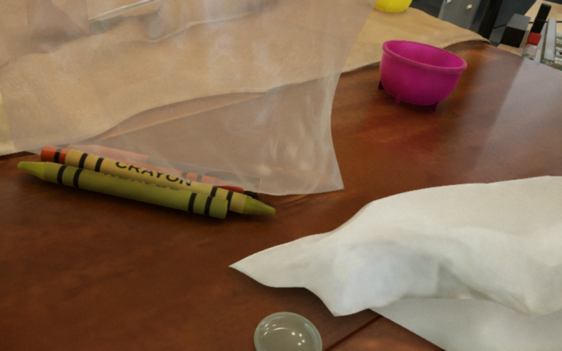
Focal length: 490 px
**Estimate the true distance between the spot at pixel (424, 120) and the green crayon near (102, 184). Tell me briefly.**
Somewhere around 8.6 in.

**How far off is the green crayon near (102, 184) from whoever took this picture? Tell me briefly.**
It's about 7.6 in away.

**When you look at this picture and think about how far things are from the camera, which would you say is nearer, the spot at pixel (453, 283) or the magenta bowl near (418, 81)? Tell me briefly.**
It looks like the spot at pixel (453, 283) is nearer.

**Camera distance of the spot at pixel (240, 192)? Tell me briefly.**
Roughly 8.1 in.

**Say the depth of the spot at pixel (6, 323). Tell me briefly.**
I'd estimate 5.5 in.

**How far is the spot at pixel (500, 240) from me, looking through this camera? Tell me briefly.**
Roughly 6.4 in from the viewpoint.

